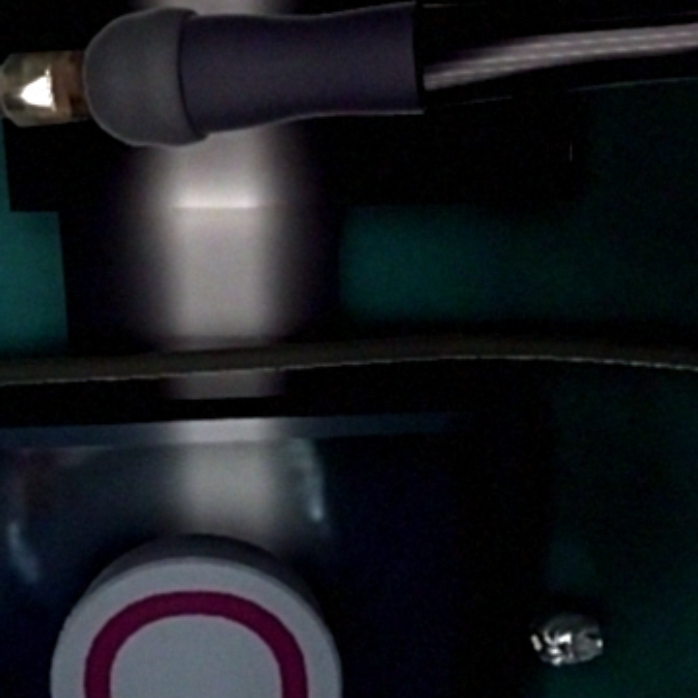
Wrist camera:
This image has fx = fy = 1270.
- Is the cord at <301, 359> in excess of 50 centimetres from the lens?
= no
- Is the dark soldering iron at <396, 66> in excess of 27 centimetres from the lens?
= no
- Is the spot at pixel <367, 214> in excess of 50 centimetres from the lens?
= no
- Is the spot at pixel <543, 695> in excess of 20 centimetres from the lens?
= yes
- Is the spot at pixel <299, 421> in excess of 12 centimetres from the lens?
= yes
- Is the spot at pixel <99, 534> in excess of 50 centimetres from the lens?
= no
